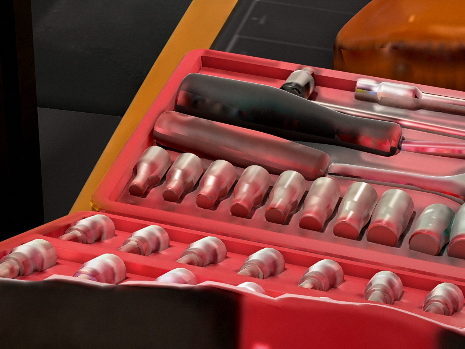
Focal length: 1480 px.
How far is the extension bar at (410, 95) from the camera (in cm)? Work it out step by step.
True span ≈ 1.0 cm
Edge pixels: (408, 109), (412, 86)
Span in pixels = √((412 - 408)² + (109 - 86)²) = 23 px
Distance from the camera = focal length × true span / span in pixels = 1480 × 1.0 / 23 = 64.3 cm
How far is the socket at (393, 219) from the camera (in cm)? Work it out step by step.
True span ≈ 1.3 cm
Edge pixels: (373, 210), (406, 225)
Span in pixels = √((406 - 373)² + (225 - 210)²) = 36 px
Distance from the camera = focal length × true span / span in pixels = 1480 × 1.3 / 36 = 53.4 cm
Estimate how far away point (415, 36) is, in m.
0.660
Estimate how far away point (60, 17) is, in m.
2.056
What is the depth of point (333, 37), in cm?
71.9
